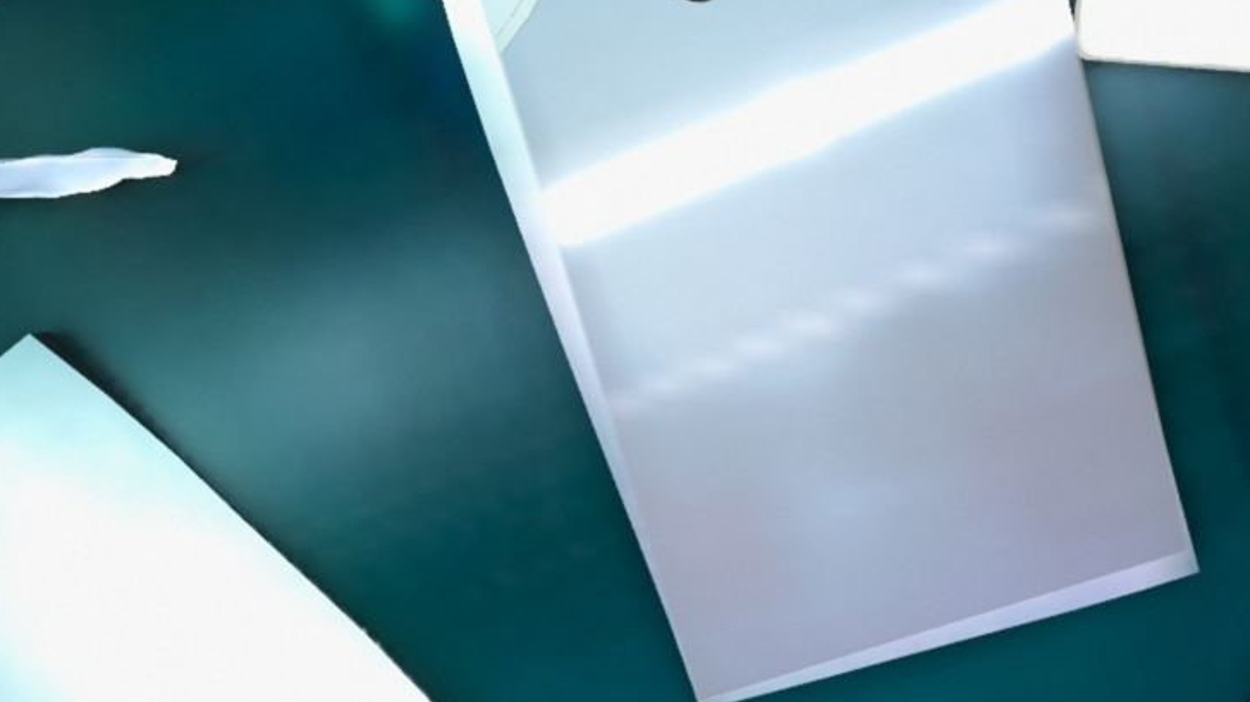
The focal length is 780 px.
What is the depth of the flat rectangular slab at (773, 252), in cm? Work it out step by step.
Actual size ~ 15.8 cm
Edge pixels: (577, 313), (1101, 151)
Size in pixels = sqrt((1101 - 577)**2 + (313 - 151)**2) = 548 px
Distance from the camera = focal length * actual size / size in pixels = 780 * 15.8 / 548 = 22.5 cm
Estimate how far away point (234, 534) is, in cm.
25.2
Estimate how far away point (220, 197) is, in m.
0.246
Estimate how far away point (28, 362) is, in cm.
24.2
